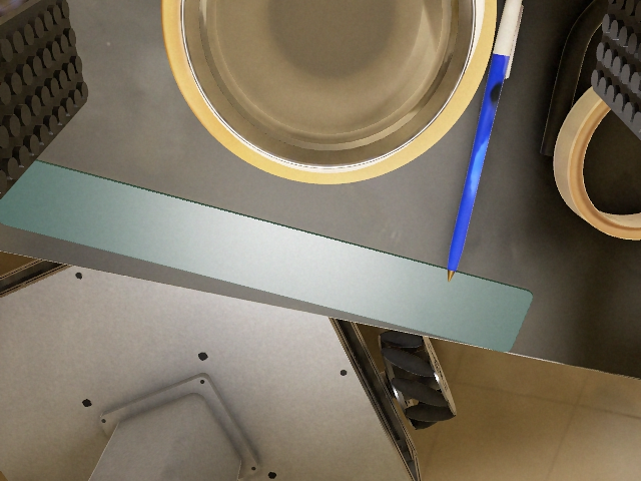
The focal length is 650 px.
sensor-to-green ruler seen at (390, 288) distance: 15 in
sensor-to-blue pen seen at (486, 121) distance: 14 in
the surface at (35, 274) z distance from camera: 40 in
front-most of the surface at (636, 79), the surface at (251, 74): the surface at (636, 79)
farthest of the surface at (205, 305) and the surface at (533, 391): the surface at (533, 391)
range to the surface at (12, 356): 36 in
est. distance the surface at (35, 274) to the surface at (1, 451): 10 in
